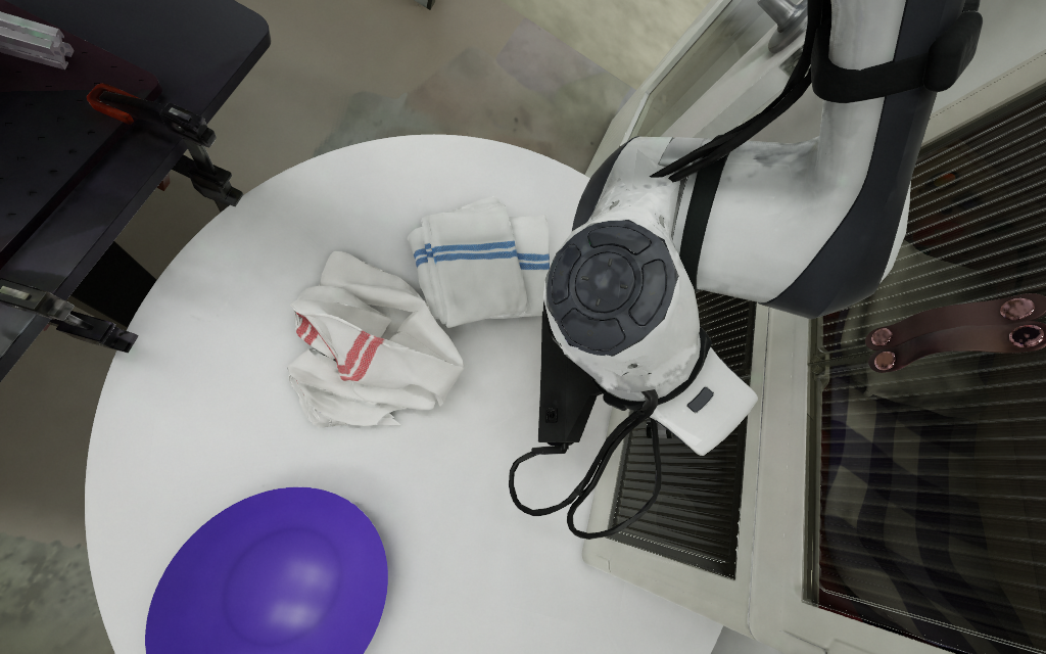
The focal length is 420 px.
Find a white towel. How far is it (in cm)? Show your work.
Position in the image: (469, 241)
Edges: (416, 268), (549, 252)
Span in the image = √((549 - 416)² + (268 - 252)²) = 134 px
Real span ≈ 20.1 cm
Distance = focal length × real span / span in the image = 420 × 20.1 / 134 = 63.0 cm
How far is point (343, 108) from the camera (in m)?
1.424
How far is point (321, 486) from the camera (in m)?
0.484
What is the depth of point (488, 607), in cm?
51.8
